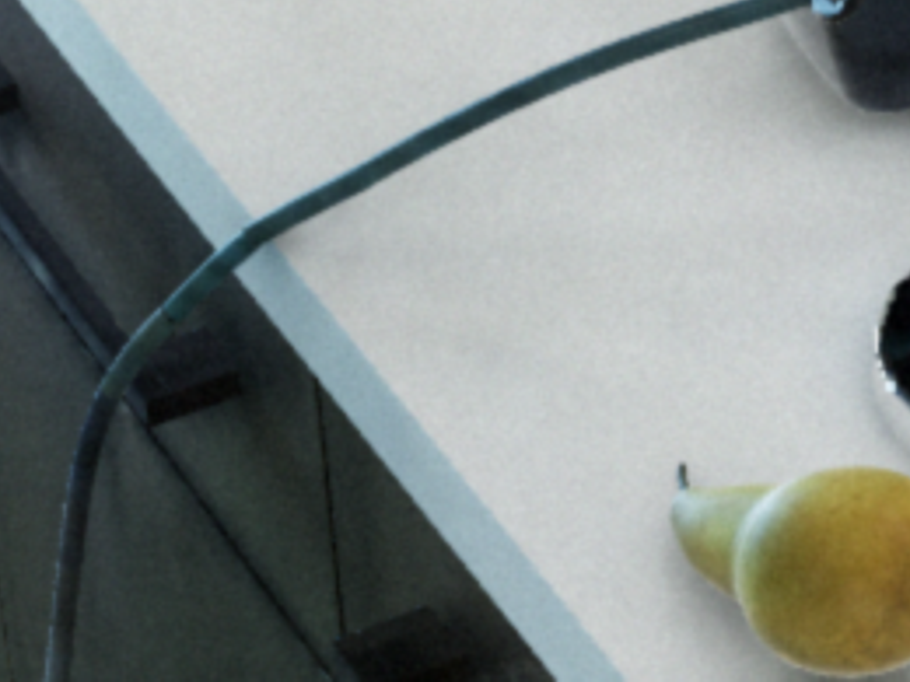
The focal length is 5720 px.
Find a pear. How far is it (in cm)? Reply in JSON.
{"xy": [817, 571], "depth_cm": 165.7}
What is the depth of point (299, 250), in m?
1.88
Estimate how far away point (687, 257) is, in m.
1.87
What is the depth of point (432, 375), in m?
1.82
